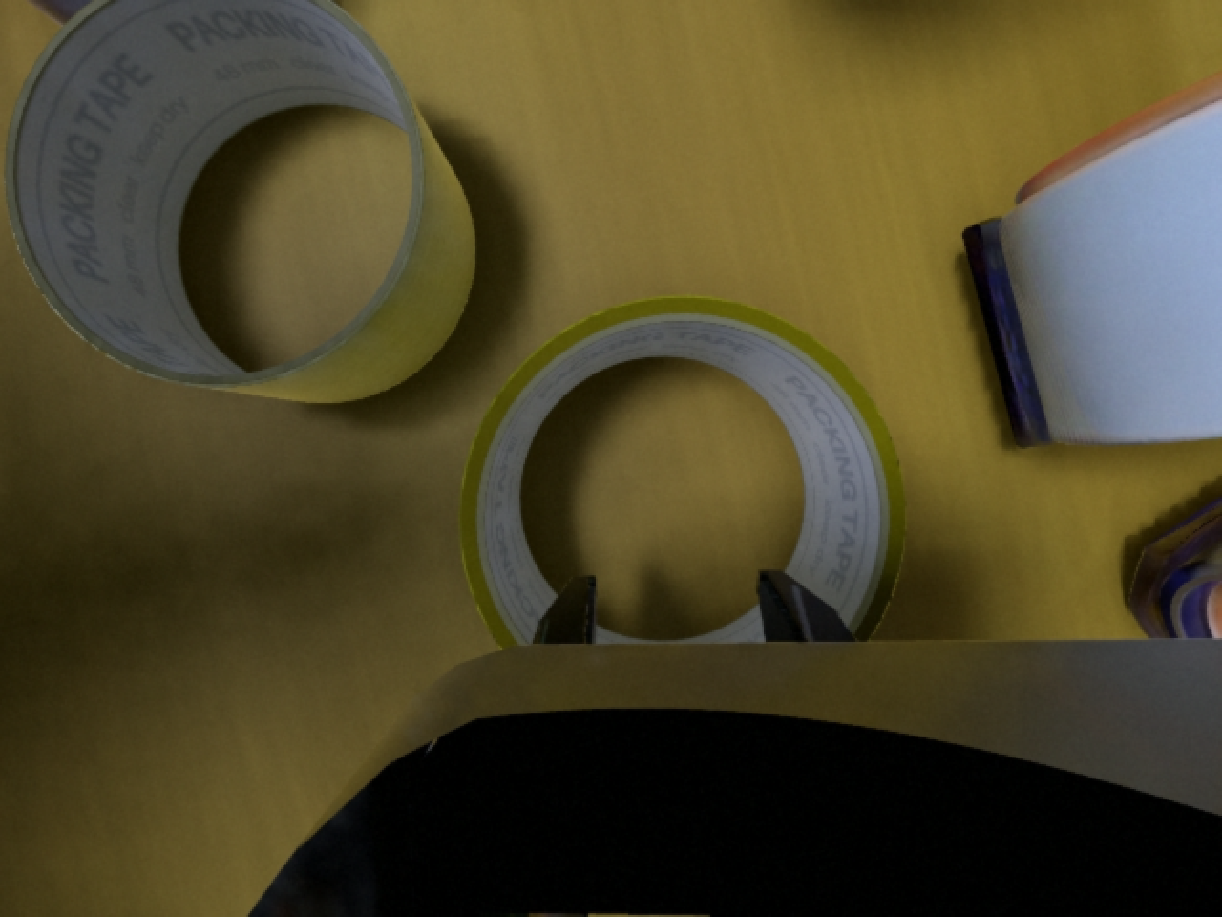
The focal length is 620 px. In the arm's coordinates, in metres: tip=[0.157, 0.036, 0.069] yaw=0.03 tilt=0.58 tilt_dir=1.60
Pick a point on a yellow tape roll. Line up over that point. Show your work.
Yellow tape roll: at (825, 425)
Where the gripper would land: (662, 550)
Error right in the picture ≈ 0.033 m
Error up in the picture ≈ 0.032 m
Picture right, in the arm's axes = (cos(yaw), sin(yaw)) = (cos(0.03), sin(0.03)) = (1.000, 0.030)
Picture up, in the arm's axes = (-sin(yaw), cos(yaw)) = (-0.030, 1.000)
Move = error right × picture right + error up × picture up = 0.033 × (1.000, 0.030) + 0.032 × (-0.030, 1.000) = (0.032, 0.033) m
New position = tip + move = (0.157, 0.036) + (0.032, 0.033) = (0.189, 0.069) m
Distance to move = √(0.032² + 0.033²) = 0.046 m
Lined up to begin with (within 0.02 m)? 0.046 ≥ 0.02, so no
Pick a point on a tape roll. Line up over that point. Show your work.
Tape roll: at (81, 203)
Where the gripper would land: (662, 550)
Error right in the picture ≈ -0.127 m
Error up in the picture ≈ 0.080 m
Picture right, in the arm's axes = (cos(yaw), sin(yaw)) = (cos(0.03), sin(0.03)) = (1.000, 0.030)
Picture up, in the arm's axes = (-sin(yaw), cos(yaw)) = (-0.030, 1.000)
Move = error right × picture right + error up × picture up = -0.127 × (1.000, 0.030) + 0.080 × (-0.030, 1.000) = (-0.129, 0.076) m
New position = tip + move = (0.157, 0.036) + (-0.129, 0.076) = (0.028, 0.112) m
Distance to move = √((-0.129)² + 0.076²) = 0.150 m
Lined up to begin with (within 0.02 m)? 0.150 ≥ 0.02, so no
